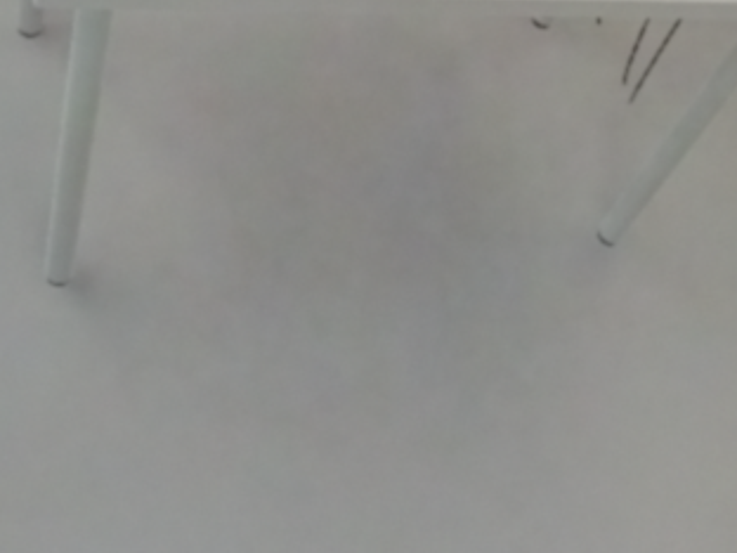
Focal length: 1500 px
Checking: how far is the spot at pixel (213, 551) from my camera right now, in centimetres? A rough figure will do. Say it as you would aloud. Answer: Two hundred one centimetres.
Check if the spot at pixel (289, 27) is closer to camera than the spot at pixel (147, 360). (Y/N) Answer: N.
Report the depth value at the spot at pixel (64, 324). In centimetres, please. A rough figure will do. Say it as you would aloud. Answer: Two hundred eleven centimetres.
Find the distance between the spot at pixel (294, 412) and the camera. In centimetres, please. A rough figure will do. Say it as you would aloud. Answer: Two hundred thirteen centimetres.
